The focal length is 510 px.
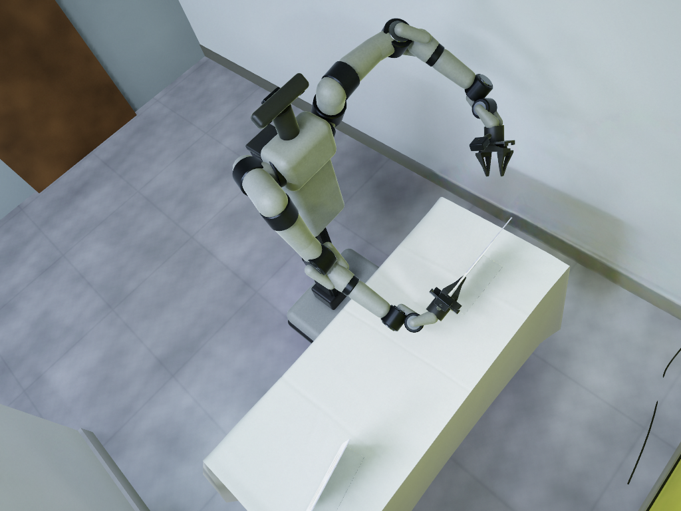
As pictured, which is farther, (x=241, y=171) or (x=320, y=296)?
(x=320, y=296)

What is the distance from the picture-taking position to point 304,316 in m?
2.373

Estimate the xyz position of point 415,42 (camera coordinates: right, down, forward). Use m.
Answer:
(0.210, -0.598, 1.428)

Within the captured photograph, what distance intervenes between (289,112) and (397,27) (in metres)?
0.389

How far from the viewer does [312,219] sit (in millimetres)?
1609

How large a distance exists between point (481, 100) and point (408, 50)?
0.255 meters

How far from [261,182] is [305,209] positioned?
27.2cm

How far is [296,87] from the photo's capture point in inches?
50.30

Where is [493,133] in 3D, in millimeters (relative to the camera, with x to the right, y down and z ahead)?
(441, -351, 1462)

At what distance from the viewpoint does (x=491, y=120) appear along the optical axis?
1454mm

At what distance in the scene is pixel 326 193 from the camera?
1.595 m

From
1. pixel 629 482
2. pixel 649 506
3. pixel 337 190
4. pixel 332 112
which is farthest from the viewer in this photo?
pixel 629 482

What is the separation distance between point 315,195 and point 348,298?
0.915 metres

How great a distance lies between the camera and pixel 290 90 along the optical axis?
50.06 inches

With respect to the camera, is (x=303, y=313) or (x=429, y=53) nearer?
(x=429, y=53)

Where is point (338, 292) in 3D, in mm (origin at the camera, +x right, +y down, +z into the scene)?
(-8, 168, 2308)

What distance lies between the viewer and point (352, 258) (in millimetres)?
2484

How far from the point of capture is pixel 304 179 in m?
1.421

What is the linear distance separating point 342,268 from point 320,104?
471 mm

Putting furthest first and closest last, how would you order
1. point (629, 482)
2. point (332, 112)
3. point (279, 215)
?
1. point (629, 482)
2. point (332, 112)
3. point (279, 215)

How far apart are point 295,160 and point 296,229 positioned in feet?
0.609

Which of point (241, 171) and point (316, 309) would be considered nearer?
point (241, 171)

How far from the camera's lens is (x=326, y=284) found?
149.7 centimetres
